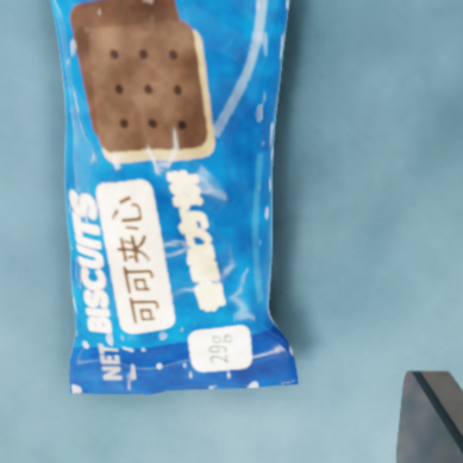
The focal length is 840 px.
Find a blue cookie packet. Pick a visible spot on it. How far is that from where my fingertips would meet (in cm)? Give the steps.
Where the fingertips would meet: at (185, 409), depth ≈ 15.7 cm
Blue cookie packet: at (142, 268), depth ≈ 20.5 cm
Ahead = object depth - fingertip depth = 20.5 - 15.7 = 4.8 cm
Right of the fingertips ≈ -1.1 cm
Down from the fingertips ≈ -3.0 cm
Straight-line distance = √(ahead² + right² + down²) = √(4.8² + (-1.1)² + (-3.0)²) = 5.8 cm
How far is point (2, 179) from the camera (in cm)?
22.2
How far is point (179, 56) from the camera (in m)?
0.19
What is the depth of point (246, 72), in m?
0.19
